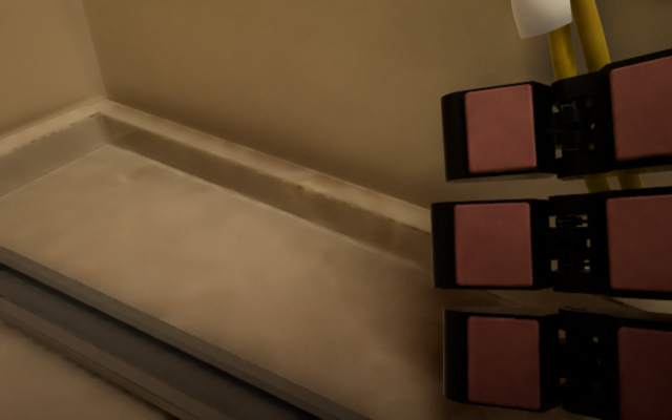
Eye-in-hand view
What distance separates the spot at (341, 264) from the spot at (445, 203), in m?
That's roughly 0.083 meters.
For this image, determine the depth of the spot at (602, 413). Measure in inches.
Around 5.0 inches.
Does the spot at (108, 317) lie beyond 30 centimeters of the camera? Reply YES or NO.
NO
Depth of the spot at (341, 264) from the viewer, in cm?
21.5 centimeters, roughly.
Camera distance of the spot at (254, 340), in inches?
I'd say 7.1 inches.
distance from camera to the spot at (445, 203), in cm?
14.1 centimeters, roughly.
